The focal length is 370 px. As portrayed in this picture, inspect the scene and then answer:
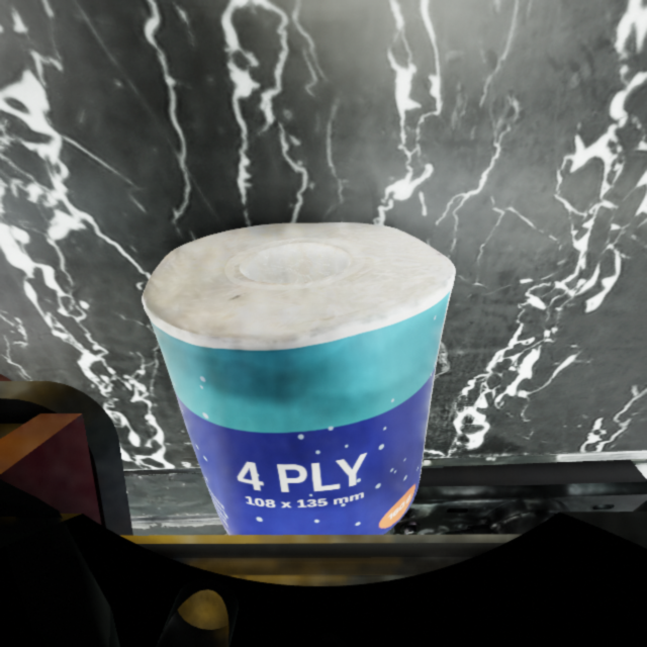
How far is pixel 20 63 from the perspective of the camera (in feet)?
0.47

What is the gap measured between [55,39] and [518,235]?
215 millimetres

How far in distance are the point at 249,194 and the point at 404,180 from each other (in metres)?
0.07

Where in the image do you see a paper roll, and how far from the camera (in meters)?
[320,385], 0.106 meters

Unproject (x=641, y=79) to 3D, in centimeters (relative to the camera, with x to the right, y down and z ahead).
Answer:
(13.0, -9.9, 15.1)

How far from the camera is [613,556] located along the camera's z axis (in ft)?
0.05

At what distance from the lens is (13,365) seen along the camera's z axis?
0.743 feet

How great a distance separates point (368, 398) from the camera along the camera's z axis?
0.11 m

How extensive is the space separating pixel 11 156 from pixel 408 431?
204 millimetres

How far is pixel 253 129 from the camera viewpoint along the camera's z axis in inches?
6.25

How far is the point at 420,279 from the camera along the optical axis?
0.12m

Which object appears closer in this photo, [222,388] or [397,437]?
[222,388]

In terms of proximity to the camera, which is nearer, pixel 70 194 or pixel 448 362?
pixel 70 194

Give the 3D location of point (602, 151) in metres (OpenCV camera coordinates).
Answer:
(0.124, -0.077, 0.165)

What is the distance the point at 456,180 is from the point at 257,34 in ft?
0.33

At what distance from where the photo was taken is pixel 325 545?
0.02m

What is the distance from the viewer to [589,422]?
262 millimetres

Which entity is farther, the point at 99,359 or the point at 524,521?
the point at 524,521
